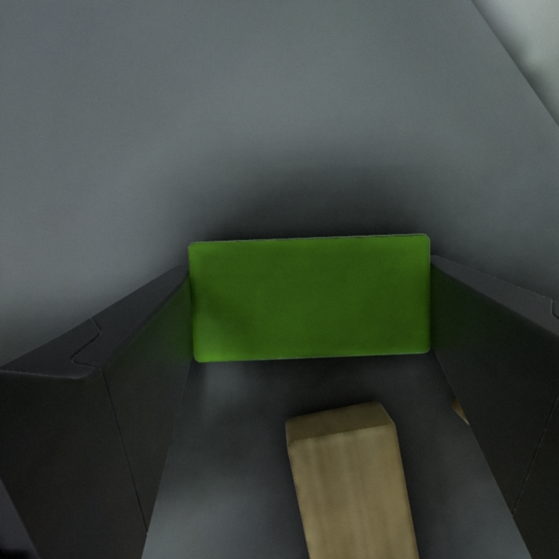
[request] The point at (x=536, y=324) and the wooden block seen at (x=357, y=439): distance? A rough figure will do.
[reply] 5 centimeters
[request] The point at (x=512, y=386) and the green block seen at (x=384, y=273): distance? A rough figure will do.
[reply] 4 centimeters
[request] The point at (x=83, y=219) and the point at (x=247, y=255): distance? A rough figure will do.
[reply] 5 centimeters
